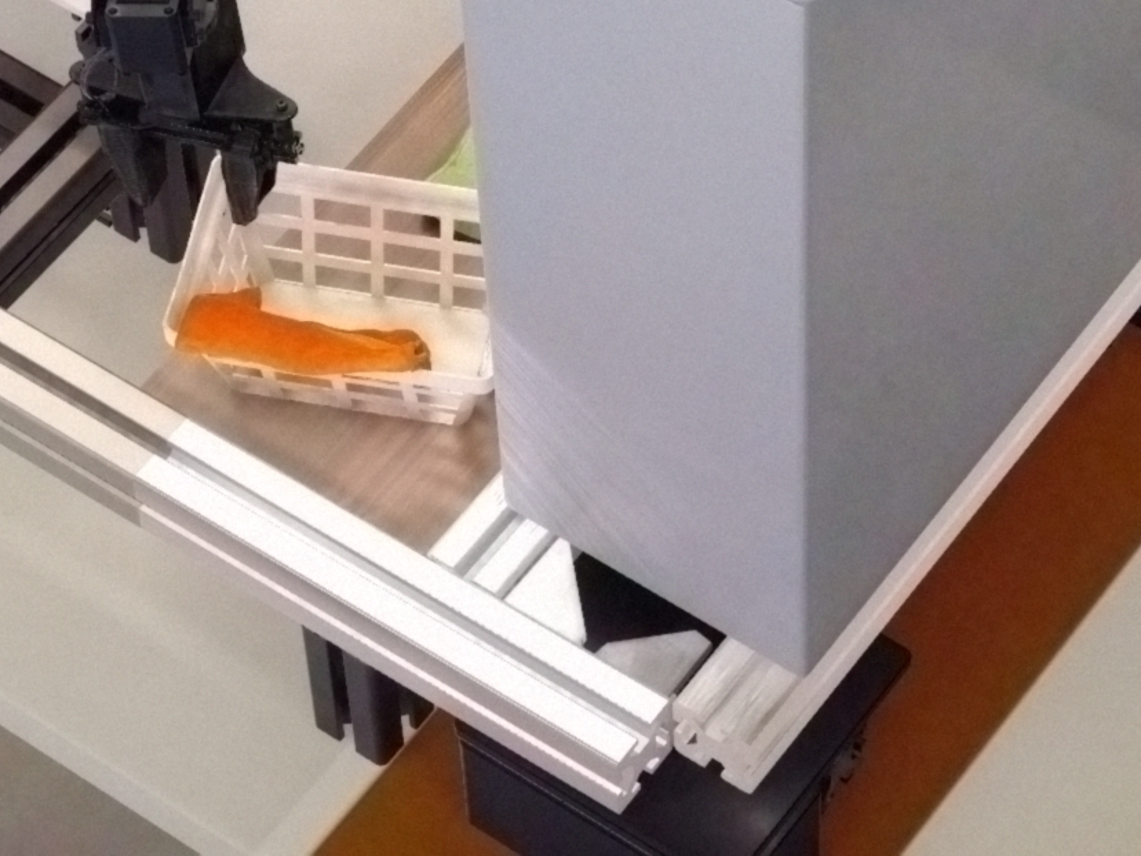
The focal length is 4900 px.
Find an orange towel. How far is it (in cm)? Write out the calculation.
Pixel: (234, 325)
Endpoints: (184, 312), (429, 359)
Size in pixels = √((429 - 184)² + (359 - 312)²) = 249 px
True size ≈ 10.6 cm
Depth = focal length × true size / size in pixels = 4900 × 10.6 / 249 = 208.6 cm
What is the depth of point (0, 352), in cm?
212.6
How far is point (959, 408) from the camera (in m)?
2.004
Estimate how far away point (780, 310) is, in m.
1.803
